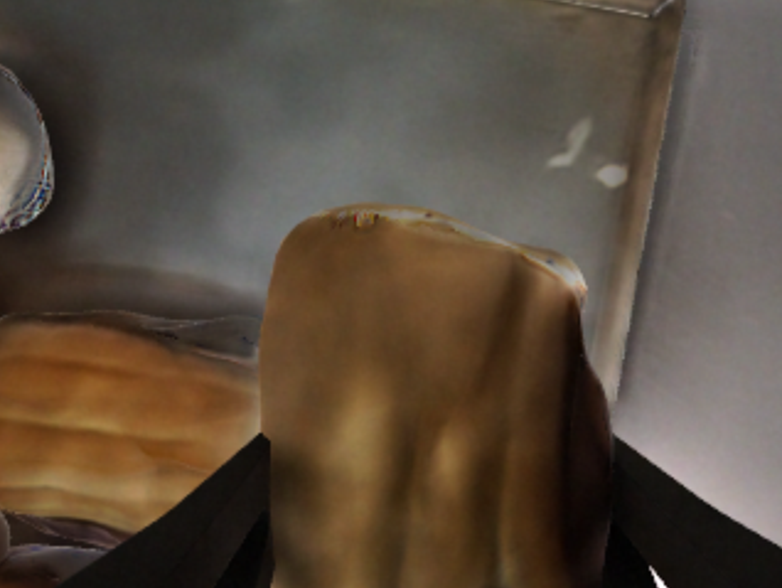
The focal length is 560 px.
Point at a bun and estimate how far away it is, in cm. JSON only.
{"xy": [490, 404], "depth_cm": 9.3}
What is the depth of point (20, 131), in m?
0.204
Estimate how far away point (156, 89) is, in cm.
22.6
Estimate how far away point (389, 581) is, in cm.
9.7
